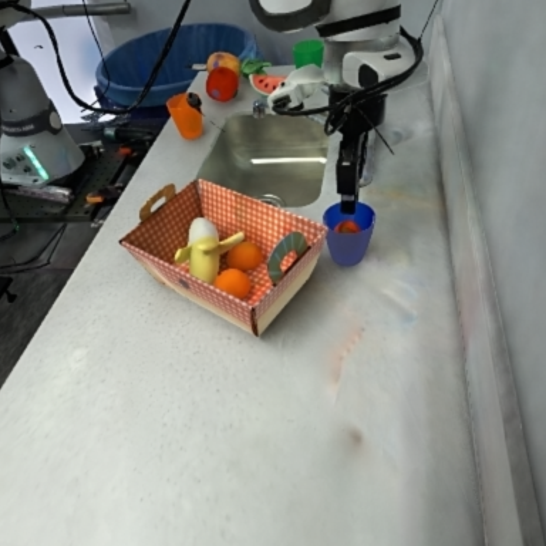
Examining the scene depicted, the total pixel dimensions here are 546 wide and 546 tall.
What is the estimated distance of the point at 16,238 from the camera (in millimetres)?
938

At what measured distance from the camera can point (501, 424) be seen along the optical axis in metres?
0.396

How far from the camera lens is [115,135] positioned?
1178 millimetres

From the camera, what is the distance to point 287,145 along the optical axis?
3.766ft

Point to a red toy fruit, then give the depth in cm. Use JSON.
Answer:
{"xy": [223, 91], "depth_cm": 110.7}

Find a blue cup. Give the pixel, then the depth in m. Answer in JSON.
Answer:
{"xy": [344, 245], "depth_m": 0.634}

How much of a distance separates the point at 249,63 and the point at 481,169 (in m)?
0.776

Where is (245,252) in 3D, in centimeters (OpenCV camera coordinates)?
(-4.5, -2.9, 67.0)

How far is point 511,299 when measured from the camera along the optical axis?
450mm

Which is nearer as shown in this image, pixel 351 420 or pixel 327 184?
pixel 351 420

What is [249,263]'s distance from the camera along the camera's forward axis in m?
0.670

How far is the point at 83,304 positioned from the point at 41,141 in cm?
48.6

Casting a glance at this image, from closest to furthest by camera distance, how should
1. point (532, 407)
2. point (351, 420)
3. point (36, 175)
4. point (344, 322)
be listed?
point (532, 407), point (351, 420), point (344, 322), point (36, 175)

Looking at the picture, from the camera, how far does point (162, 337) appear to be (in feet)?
2.026

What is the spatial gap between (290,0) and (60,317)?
1.788 feet

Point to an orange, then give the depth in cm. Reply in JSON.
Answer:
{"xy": [250, 258], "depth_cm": 66.9}

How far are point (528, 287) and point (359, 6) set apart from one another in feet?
1.125

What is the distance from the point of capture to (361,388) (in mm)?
528

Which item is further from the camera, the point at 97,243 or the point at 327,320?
the point at 97,243

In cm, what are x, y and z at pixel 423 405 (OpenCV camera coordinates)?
(17.8, 16.2, 50.5)
